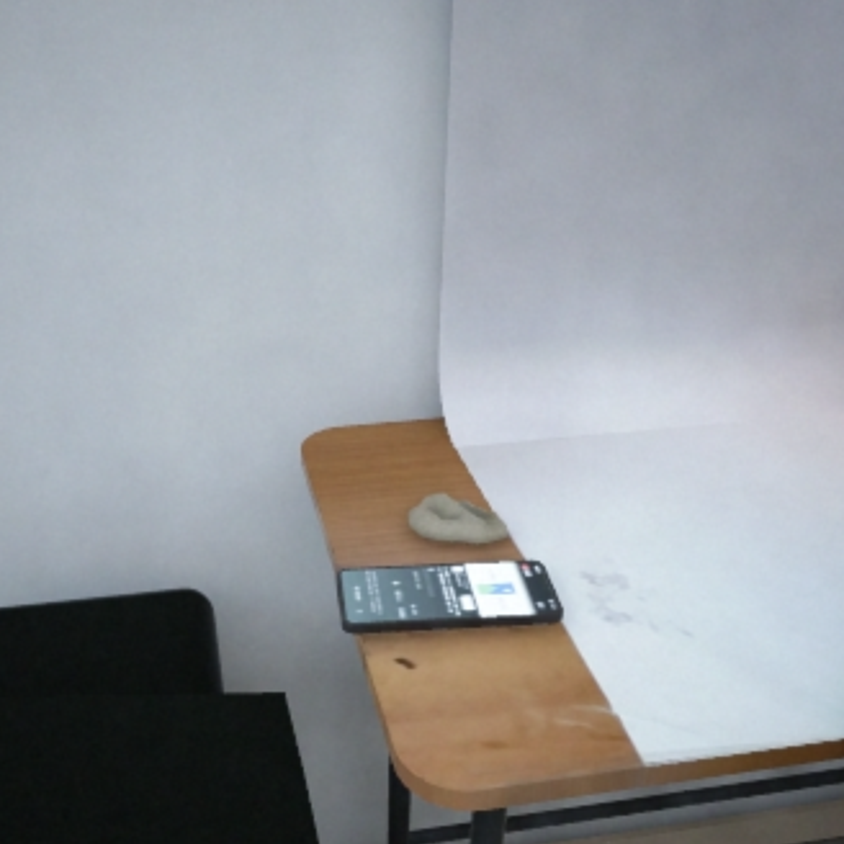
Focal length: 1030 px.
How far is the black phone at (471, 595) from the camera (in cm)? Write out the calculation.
Actual size ~ 16.2 cm
Edges: (337, 602), (555, 591)
Size in pixels = sqrt((555 - 337)**2 + (602 - 591)**2) = 218 px
Depth = focal length * actual size / size in pixels = 1030 * 16.2 / 218 = 76.5 cm
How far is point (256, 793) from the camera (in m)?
0.680
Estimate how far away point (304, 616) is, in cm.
115.0
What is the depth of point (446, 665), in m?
0.707
